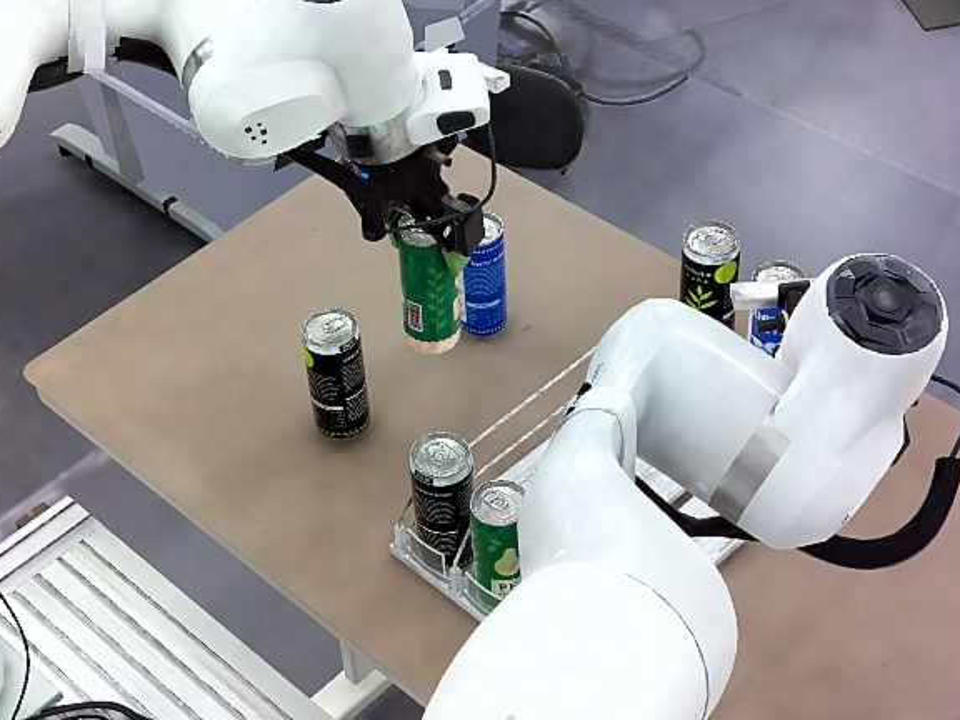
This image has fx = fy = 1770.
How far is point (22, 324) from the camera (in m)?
3.308
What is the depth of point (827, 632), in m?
1.557
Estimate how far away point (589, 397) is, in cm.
100.1
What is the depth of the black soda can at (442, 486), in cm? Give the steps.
Physical size: about 11.4 cm
Opposite edges: (442, 432), (442, 552)
Size in the image = 552 - 432 = 120 px
Distance from the camera = focal length * physical size / size in the image = 1770 * 11.4 / 120 = 168.2 cm
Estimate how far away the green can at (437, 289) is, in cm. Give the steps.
Physical size: about 5.2 cm
Opposite edges: (402, 292), (459, 288)
Size in the image = sqrt((459 - 402)^2 + (292 - 288)^2) = 57 px
Distance from the camera = focal length * physical size / size in the image = 1770 * 5.2 / 57 = 161.5 cm
